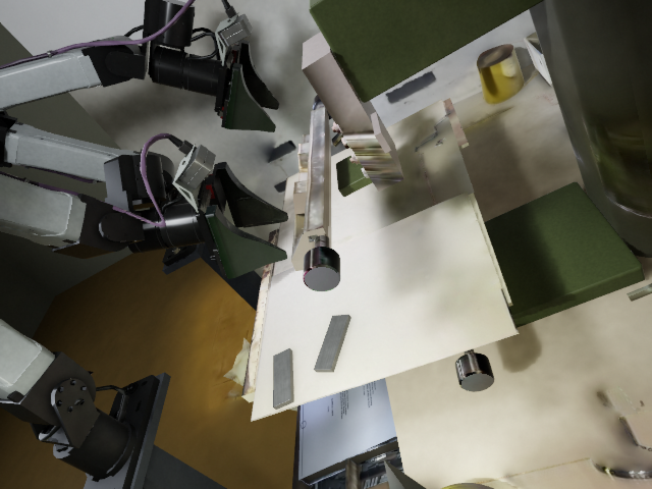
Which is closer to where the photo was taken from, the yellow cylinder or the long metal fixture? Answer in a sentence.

In the comparison between the yellow cylinder and the long metal fixture, the closer to the camera is the long metal fixture.

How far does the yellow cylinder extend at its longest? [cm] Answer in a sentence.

Measured end to end, the yellow cylinder is approximately 10.0 centimetres.

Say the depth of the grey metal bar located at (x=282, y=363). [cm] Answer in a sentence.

The grey metal bar located at (x=282, y=363) appears at a camera distance of 56.2 centimetres.

